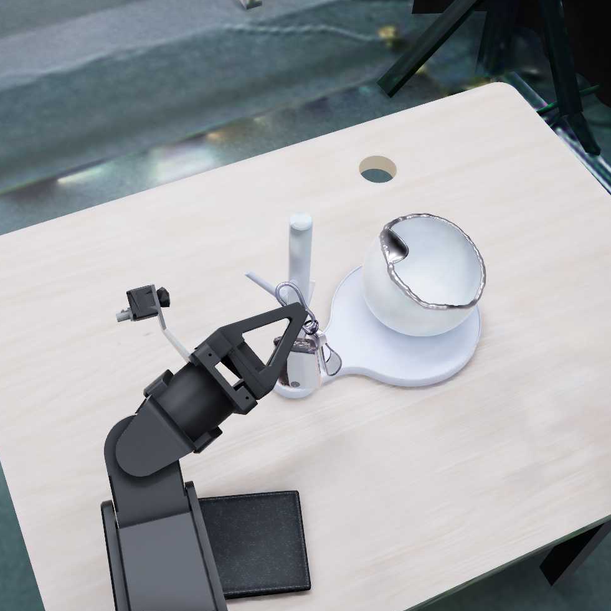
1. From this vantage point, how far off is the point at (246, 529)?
84cm
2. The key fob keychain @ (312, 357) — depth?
78cm
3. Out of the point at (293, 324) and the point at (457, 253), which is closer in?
the point at (293, 324)
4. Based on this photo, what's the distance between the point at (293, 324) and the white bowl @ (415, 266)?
30cm
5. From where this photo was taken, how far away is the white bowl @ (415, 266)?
101cm
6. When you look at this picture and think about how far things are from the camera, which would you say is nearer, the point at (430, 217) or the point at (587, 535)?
the point at (430, 217)
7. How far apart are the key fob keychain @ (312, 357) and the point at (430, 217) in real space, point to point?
27cm
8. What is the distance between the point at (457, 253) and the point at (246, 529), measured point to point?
39cm
